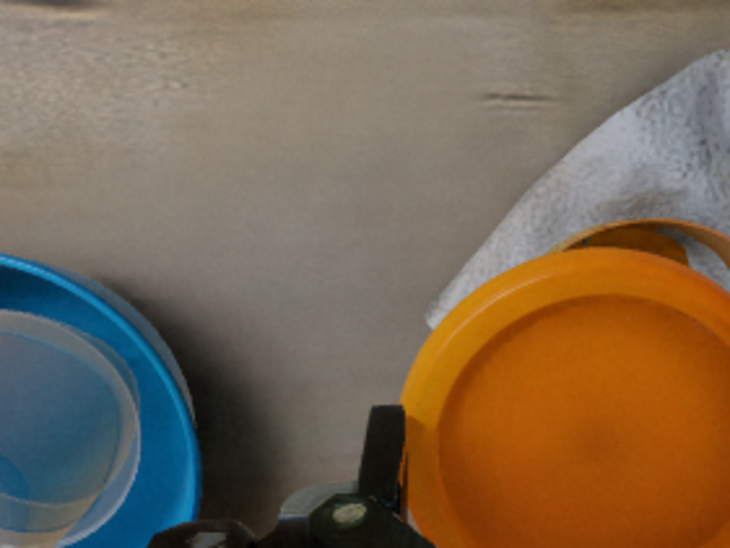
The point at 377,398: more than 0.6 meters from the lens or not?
no
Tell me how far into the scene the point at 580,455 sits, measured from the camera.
approx. 15.3 centimeters
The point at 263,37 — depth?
approx. 22.0 centimeters
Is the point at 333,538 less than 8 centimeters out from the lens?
no
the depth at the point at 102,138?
approx. 23.1 centimeters
